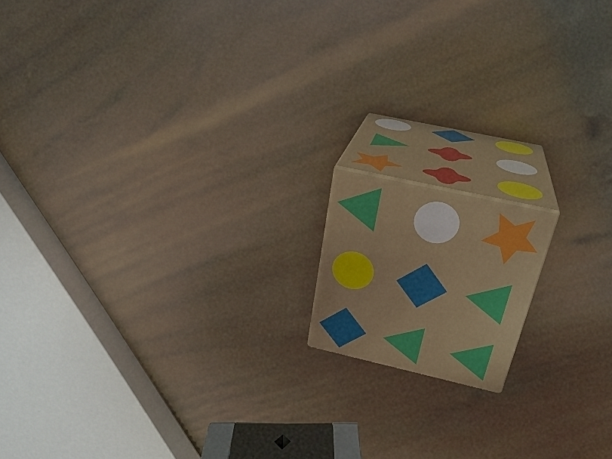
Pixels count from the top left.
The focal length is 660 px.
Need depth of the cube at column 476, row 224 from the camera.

6.2 inches.

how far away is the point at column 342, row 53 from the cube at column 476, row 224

3.0 inches.

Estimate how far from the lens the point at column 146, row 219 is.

9.6 inches.

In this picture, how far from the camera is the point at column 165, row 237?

9.7 inches.

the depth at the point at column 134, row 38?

8.6 inches.

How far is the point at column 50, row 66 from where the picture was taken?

9.0 inches.

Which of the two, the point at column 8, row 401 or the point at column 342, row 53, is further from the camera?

The point at column 8, row 401.

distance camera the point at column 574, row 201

8.0 inches.

